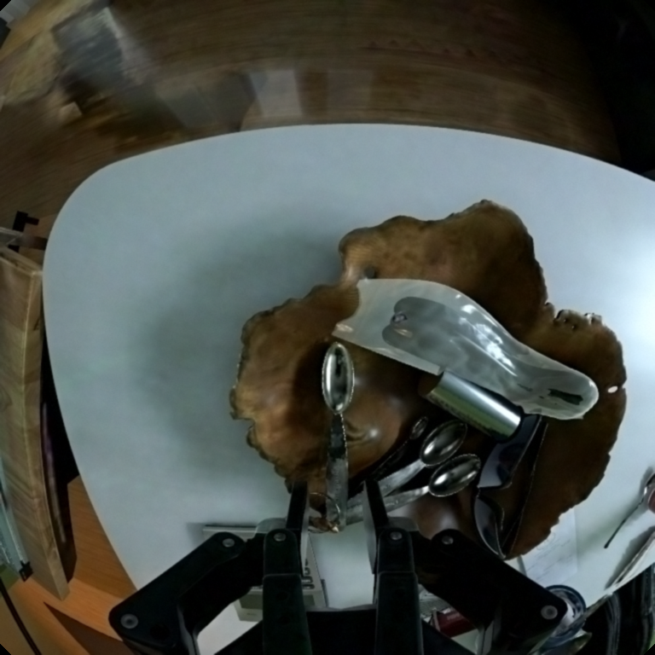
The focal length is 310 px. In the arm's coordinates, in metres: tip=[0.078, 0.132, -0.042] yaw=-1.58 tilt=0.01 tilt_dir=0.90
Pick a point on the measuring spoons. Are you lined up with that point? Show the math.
Measuring spoons: pixel (464, 470)
Going straight down, the gripper lands at: (334, 456)
Gap right in the picture ≈ 0.105 m
Gap up in the picture ≈ -0.041 m
Picture right, in the arm's axes = (cos(yaw), sin(yaw)) = (cos(-1.58), sin(-1.58)) = (-0.009, -1.000)
Picture up, in the arm's axes = (-sin(yaw), cos(yaw)) = (1.000, -0.009)
Move = gap right · picture right + gap up · picture up = 0.105 · (-0.009, -1.000) + (-0.041) · (1.000, -0.009) = (-0.042, -0.105) m
New position = tip + move = (0.078, 0.132) + (-0.042, -0.105) = (0.036, 0.027) m
Distance to move = √((-0.042)² + (-0.105)²) = 0.113 m
Lined up (within 0.02 m)? 0.113 ≥ 0.02, so no
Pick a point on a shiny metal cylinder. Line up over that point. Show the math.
Shiny metal cylinder: pixel (452, 388)
Going straight down, the gripper lands at: (334, 456)
Gap right in the picture ≈ 0.074 m
Gap up in the picture ≈ 0.040 m
Picture right, in the arm's axes = (cos(yaw), sin(yaw)) = (cos(-1.58), sin(-1.58)) = (-0.009, -1.000)
Picture up, in the arm's axes = (-sin(yaw), cos(yaw)) = (1.000, -0.009)
Move = gap right · picture right + gap up · picture up = 0.074 · (-0.009, -1.000) + 0.040 · (1.000, -0.009) = (0.039, -0.074) m
New position = tip + move = (0.078, 0.132) + (0.039, -0.074) = (0.117, 0.058) m
Distance to move = √(0.039² + (-0.074)²) = 0.084 m
Lined up before moving (within 0.02 m)? 0.084 ≥ 0.02, so no
